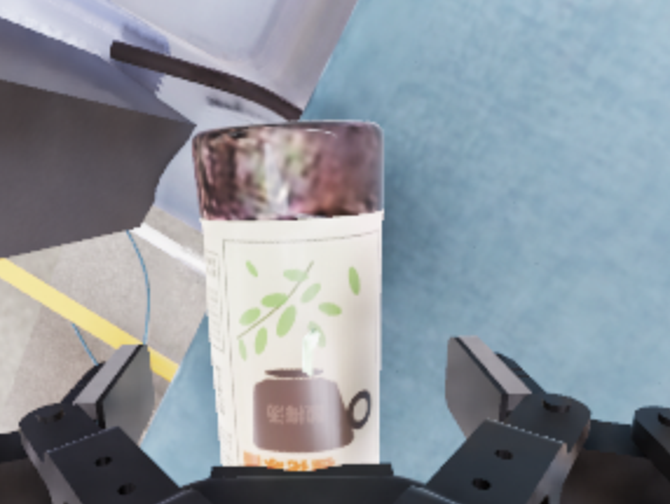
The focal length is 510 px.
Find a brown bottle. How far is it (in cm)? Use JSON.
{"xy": [294, 216], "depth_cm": 15.4}
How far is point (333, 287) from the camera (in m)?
0.163
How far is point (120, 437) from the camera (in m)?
0.086
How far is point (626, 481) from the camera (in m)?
0.094
